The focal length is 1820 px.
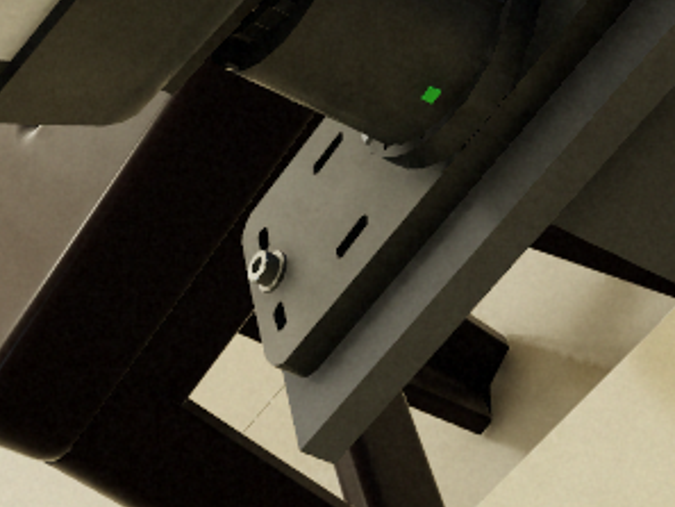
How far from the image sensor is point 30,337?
774 millimetres

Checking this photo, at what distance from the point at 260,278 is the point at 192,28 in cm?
12.3

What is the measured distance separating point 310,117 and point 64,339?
14.6 cm

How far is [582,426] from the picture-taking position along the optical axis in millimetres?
432

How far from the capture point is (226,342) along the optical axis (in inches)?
31.44

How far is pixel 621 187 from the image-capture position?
498mm

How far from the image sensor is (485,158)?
48.0 cm

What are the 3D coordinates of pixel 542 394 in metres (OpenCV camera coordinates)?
(0.131, 0.091, 1.193)

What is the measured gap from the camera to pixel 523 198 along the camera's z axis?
18.33 inches

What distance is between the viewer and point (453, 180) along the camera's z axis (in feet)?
1.586

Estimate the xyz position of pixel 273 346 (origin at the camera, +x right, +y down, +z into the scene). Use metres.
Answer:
(-0.018, 0.027, 0.523)

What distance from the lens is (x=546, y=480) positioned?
0.436 metres

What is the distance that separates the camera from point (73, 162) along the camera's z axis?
0.792 metres

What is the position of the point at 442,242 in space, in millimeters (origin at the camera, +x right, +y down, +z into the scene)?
(28, -3, 488)

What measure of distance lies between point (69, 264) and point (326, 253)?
10.42 inches

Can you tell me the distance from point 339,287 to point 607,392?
9.9 cm
